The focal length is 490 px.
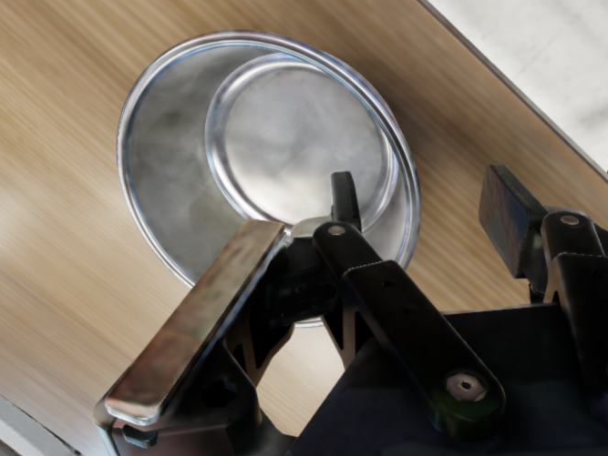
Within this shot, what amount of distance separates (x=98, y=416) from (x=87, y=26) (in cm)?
20.1

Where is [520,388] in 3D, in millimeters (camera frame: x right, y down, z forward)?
(36, 26, 79)

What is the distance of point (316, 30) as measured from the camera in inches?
7.50

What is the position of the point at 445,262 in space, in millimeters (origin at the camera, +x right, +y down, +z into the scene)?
(66, 16, 223)

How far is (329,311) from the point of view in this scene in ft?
0.418

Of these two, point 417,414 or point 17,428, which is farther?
point 17,428

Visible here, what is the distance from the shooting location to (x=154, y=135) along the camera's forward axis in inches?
7.86

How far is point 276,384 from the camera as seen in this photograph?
1.000 feet

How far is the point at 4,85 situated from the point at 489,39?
0.747 metres

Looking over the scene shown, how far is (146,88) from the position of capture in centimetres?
17.2

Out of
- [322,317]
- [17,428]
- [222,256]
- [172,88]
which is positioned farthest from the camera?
[17,428]

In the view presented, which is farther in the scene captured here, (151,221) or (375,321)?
(151,221)

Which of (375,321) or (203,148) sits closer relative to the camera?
(375,321)

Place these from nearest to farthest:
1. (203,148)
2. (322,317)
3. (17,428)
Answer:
(322,317), (203,148), (17,428)

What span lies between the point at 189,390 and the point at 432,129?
0.491 ft

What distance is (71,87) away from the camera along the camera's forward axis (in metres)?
0.243

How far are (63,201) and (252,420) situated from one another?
248 mm

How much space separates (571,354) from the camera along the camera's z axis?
0.085m

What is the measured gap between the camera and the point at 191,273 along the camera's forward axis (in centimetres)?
21.3

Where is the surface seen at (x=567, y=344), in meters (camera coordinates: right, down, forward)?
(0.048, 0.021, 0.087)

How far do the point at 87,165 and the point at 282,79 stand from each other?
0.413 feet

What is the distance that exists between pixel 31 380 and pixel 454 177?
37.3cm

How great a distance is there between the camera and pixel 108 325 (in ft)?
1.085
